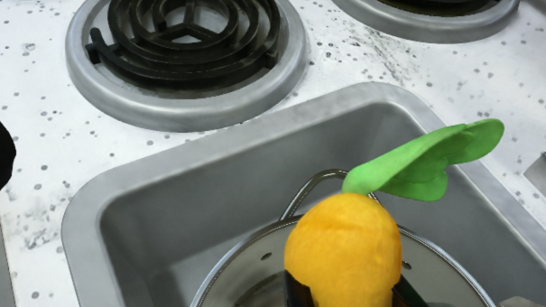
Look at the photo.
measured depth of the point at <91, 125>: 0.220m
the point at <515, 302> → the carrot plushy near <339, 226> length: 0.053m
the carrot plushy near <339, 226> observed depth: 0.147m
distance camera to the point at <106, 211>: 0.191m
the point at <449, 296> distance from lens: 0.201m
the point at <441, 285> depth estimate: 0.202m
direct distance the point at <91, 125>–the point at <513, 244>: 0.202m
